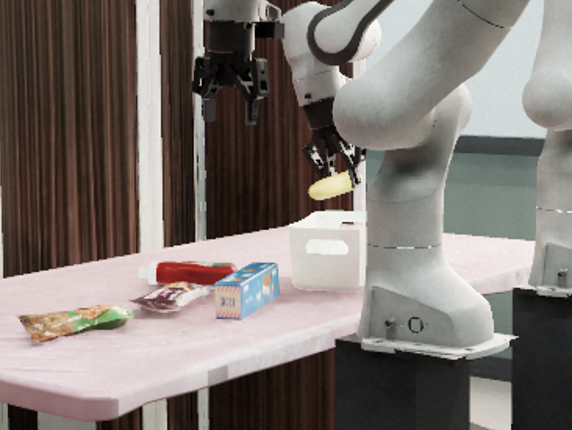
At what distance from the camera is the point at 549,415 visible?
2234mm

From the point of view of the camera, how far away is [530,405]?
2256 mm

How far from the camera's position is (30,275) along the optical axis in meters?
2.442

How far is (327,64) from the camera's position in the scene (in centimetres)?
226.7

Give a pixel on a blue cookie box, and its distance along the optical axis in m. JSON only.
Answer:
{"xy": [255, 282], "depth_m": 2.095}

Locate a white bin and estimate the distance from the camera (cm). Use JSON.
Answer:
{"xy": [328, 250], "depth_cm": 246.6}

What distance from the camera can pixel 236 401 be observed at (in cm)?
326.5

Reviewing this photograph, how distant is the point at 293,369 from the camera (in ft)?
10.812

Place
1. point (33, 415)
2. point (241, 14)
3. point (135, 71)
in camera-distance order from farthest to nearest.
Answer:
point (135, 71)
point (33, 415)
point (241, 14)

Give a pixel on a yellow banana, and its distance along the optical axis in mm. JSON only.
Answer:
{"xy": [343, 182], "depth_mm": 2357}

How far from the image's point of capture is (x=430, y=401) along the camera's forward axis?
1.824 meters

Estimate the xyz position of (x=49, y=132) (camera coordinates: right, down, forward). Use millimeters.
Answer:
(-474, -166, 2583)

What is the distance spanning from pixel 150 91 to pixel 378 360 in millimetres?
1182

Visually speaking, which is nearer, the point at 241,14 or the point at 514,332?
the point at 241,14

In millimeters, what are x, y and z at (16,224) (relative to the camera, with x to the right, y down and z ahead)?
(-521, 18, 2502)

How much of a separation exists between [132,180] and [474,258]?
2.530 feet

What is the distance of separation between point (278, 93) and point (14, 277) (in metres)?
1.019

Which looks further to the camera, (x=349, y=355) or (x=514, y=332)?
(x=514, y=332)

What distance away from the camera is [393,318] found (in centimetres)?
181.2

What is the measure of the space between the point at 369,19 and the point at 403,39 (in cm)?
46.0
